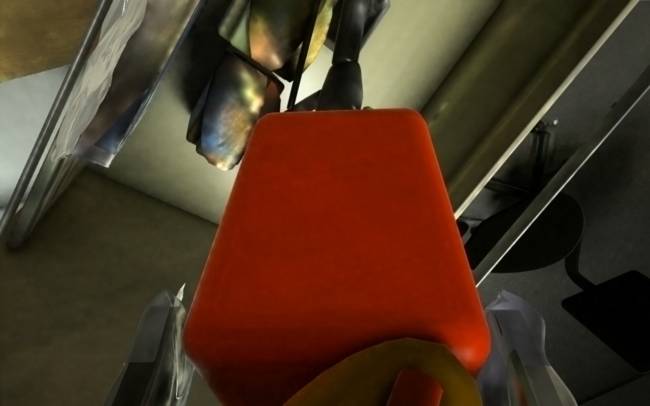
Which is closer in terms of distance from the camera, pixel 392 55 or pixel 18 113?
pixel 392 55

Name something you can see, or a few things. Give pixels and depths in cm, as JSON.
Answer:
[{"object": "clear bag", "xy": [143, 55], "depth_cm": 24.3}]

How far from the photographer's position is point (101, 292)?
0.29 m

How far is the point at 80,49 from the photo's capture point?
0.16 meters

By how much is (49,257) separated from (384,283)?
1.005 ft

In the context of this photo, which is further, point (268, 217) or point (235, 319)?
point (268, 217)

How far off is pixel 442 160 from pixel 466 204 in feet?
0.24

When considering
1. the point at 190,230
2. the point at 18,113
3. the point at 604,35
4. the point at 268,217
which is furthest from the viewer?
the point at 18,113

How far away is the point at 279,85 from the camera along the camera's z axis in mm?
340

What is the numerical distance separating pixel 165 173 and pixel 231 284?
15.68 inches

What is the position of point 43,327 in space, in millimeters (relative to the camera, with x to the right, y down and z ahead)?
(-183, 81, 239)

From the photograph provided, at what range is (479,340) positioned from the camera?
3.04 inches

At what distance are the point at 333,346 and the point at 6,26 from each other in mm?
596

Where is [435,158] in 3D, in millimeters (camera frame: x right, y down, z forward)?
(38, -15, 127)

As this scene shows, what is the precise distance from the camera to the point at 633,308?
1520 millimetres

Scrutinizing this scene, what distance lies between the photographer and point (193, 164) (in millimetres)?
449

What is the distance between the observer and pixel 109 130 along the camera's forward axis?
0.857 feet

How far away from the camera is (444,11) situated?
1.456ft
